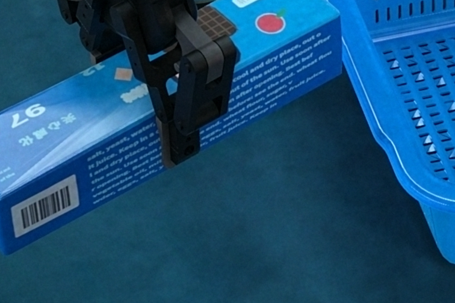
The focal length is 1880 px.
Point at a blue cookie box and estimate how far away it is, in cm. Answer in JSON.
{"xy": [89, 154], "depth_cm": 93.2}
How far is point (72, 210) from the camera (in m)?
0.950
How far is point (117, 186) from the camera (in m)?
0.960
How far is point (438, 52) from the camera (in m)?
1.218
